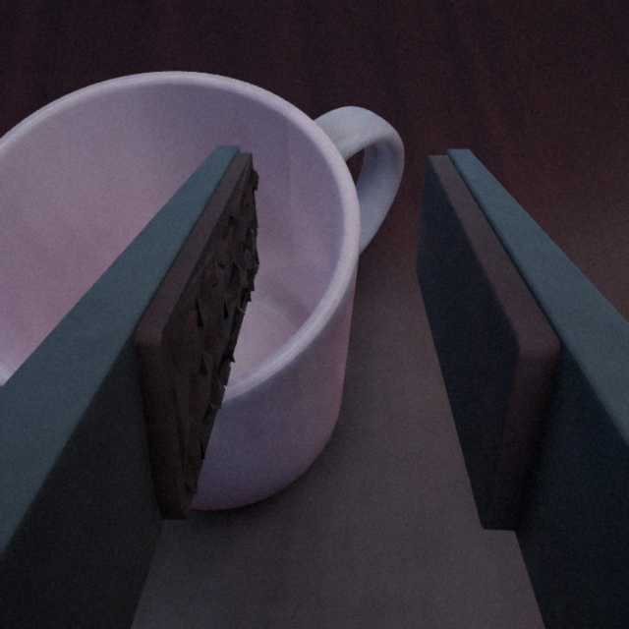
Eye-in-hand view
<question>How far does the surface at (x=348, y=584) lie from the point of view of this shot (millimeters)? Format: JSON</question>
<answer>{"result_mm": 179}</answer>
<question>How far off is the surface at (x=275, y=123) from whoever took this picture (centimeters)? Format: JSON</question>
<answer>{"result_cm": 13.8}</answer>
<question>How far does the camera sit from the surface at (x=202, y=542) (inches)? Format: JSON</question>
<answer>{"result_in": 7.3}</answer>
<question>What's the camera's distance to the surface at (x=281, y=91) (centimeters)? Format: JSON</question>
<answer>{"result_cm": 26.7}</answer>
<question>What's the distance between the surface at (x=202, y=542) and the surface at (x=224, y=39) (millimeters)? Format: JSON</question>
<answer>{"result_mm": 217}</answer>
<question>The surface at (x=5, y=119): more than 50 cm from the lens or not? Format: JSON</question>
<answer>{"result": false}</answer>
